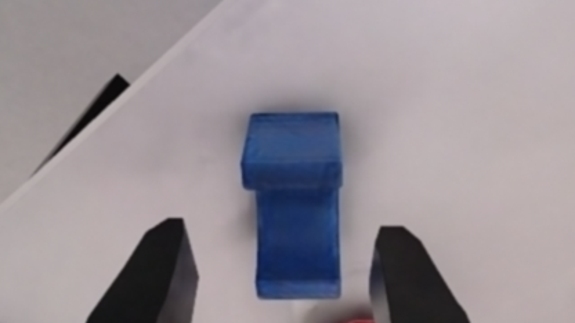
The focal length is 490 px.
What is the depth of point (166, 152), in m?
0.173
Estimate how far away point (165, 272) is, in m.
0.117
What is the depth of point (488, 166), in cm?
17.5
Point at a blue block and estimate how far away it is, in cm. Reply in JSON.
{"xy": [300, 243], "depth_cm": 17.4}
